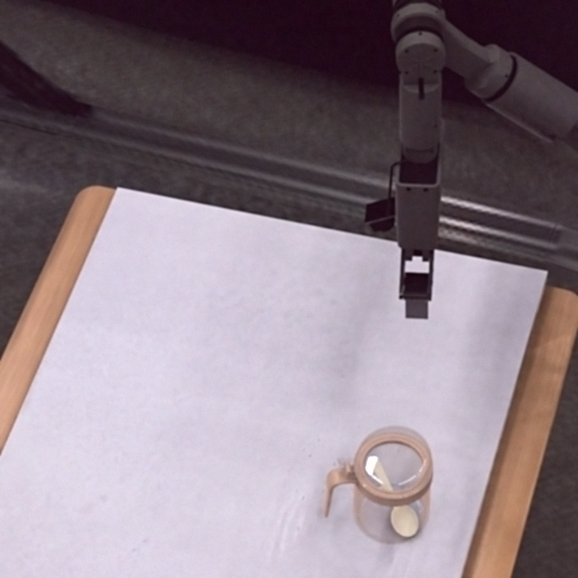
What's the 3D distance the surface at x=516, y=73 to the clear jar seen at x=381, y=485 (centimeters)? Round it. Just the number.
43

Say the depth of the surface at x=245, y=564. Use centimeters. Round it. Just the number.
225

how far is it the surface at x=131, y=220 to the surface at x=35, y=486
Use centimeters. Round it. Just the number.
37

